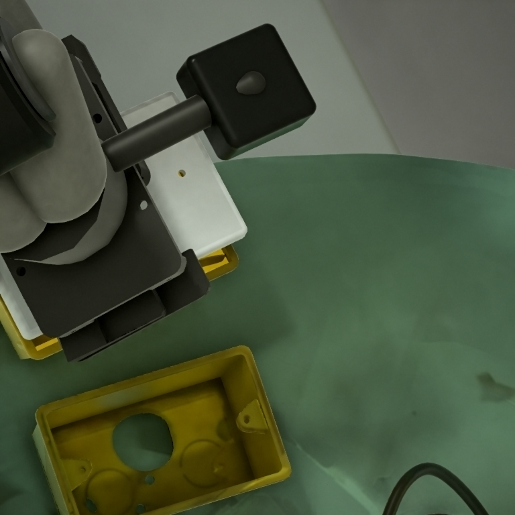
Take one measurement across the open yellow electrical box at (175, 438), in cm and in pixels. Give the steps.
Real span ≈ 10.9 cm
Opposite edges: (46, 478), (271, 410)
Apparent span = √((271 − 46)² + (478 − 410)²) = 235 px
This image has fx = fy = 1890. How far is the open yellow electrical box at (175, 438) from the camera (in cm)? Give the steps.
Depth = focal length × real span ÷ apparent span = 1890 × 10.9 ÷ 235 = 87.7 cm
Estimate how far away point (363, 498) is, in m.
0.933
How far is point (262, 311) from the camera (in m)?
0.946
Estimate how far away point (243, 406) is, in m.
0.909
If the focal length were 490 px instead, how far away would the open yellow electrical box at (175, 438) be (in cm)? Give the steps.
Depth = focal length × real span ÷ apparent span = 490 × 10.9 ÷ 235 = 22.7 cm
